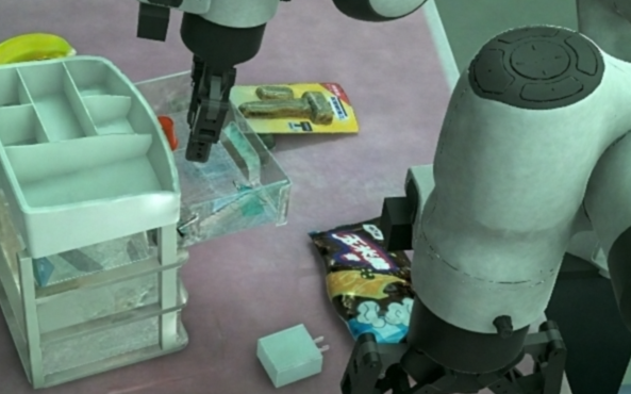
Depth reading at the white charger plug at (283, 362)? (Unit: meters)
Answer: about 1.38 metres
The spot at (36, 323) closer than 0.56 metres to the lens? Answer yes or no.
Answer: no
Is the spot at (36, 329) located more distant from the camera compared to the spot at (461, 170)? Answer yes or no.
Answer: yes
